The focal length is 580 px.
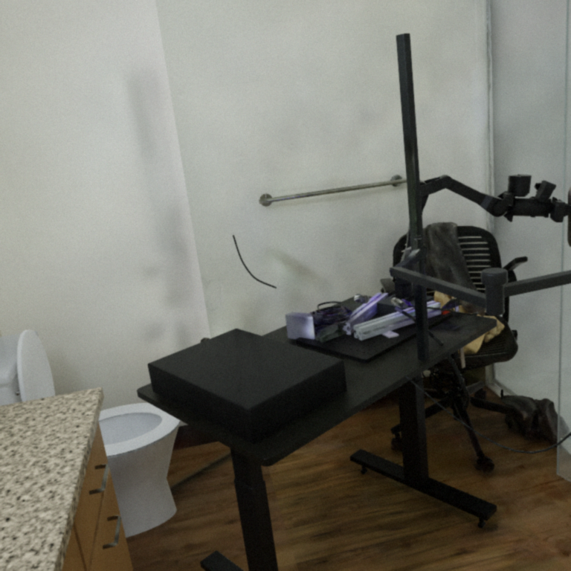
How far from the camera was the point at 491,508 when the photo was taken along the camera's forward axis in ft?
6.498

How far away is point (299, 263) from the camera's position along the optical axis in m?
2.630

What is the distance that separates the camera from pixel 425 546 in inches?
77.40

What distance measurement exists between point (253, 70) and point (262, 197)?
523 millimetres

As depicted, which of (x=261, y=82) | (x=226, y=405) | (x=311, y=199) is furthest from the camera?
(x=311, y=199)

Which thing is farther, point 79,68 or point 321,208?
point 321,208

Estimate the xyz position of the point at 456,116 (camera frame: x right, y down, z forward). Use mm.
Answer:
(773, -763, 2595)

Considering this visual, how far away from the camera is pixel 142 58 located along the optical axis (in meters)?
2.287

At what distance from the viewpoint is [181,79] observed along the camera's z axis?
2.335 metres

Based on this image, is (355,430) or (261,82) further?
(355,430)

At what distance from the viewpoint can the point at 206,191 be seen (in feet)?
8.095

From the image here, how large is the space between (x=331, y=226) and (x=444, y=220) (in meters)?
0.551

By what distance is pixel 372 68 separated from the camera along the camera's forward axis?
2469mm

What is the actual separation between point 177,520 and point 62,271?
112.5 cm

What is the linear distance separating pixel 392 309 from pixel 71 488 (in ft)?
3.997

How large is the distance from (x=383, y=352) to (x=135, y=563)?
119.3 centimetres

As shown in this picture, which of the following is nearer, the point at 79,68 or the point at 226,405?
the point at 226,405

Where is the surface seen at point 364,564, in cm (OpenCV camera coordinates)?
(26.4, 93.0, 191.8)

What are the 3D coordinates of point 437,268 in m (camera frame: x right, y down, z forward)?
(0.662, -0.076, 2.505)

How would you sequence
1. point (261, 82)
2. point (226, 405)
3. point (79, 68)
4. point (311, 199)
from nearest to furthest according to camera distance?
point (226, 405), point (79, 68), point (261, 82), point (311, 199)

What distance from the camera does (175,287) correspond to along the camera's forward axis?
254.8 cm

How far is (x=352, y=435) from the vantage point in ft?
8.811

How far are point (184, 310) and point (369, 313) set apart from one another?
96.1 centimetres
